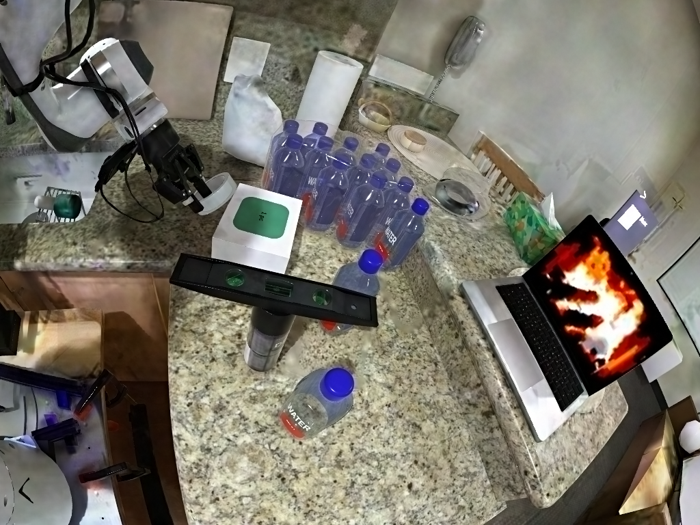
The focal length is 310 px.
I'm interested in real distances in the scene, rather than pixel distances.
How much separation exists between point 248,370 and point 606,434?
2.353ft

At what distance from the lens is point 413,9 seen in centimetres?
76.0

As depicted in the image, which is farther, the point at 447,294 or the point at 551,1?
the point at 551,1

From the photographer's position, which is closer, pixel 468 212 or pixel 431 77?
pixel 468 212

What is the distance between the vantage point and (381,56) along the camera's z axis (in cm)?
87.7

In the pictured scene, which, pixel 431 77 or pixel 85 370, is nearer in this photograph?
pixel 85 370

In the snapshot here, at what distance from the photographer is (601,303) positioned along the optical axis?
0.470 meters

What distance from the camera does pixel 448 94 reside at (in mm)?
1061

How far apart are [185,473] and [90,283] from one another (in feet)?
1.473

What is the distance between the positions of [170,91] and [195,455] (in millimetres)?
906

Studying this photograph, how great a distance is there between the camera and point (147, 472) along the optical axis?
0.391 metres

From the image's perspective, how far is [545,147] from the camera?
4.679 ft

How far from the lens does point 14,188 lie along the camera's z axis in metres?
0.552

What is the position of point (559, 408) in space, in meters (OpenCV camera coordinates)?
(0.364, 0.254, 0.413)

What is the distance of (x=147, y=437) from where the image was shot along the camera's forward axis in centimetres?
81.2

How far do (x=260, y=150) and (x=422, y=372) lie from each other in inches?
23.45

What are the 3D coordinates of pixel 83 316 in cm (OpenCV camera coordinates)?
(-53.3, 10.8, 45.2)
